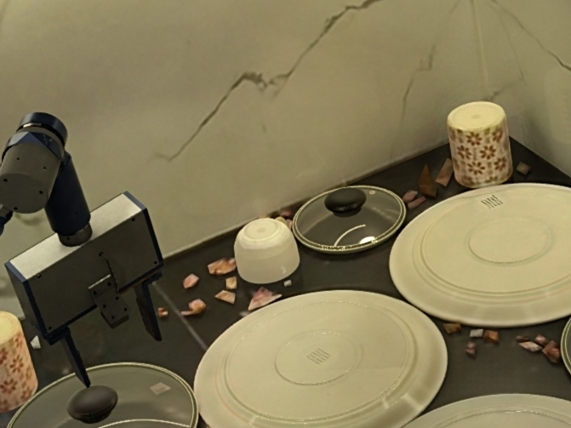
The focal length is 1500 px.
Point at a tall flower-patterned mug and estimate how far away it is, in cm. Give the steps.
Position in the image: (478, 156)
Edge pixels: (473, 102), (485, 187)
Apparent span = √((485 − 473)² + (187 − 102)²) = 86 px
Actual span ≈ 11.9 cm
Distance = focal length × actual span / apparent span = 1500 × 11.9 / 86 = 207.6 cm
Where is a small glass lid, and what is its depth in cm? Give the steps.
Position in the image: (339, 217)
Edge pixels: (292, 231), (404, 208)
Apparent span = √((404 − 292)² + (231 − 208)²) = 114 px
Actual span ≈ 15.5 cm
Distance = focal length × actual span / apparent span = 1500 × 15.5 / 114 = 203.9 cm
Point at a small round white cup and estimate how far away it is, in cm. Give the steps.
Position in the image: (269, 243)
Edge pixels: (258, 218), (272, 282)
Apparent span = √((272 − 258)² + (282 − 218)²) = 66 px
Actual span ≈ 8.8 cm
Distance = focal length × actual span / apparent span = 1500 × 8.8 / 66 = 200.0 cm
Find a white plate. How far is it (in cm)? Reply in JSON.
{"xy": [347, 368], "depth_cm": 175.3}
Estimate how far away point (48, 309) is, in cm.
156.3
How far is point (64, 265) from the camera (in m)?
1.553
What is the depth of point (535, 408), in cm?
163.0
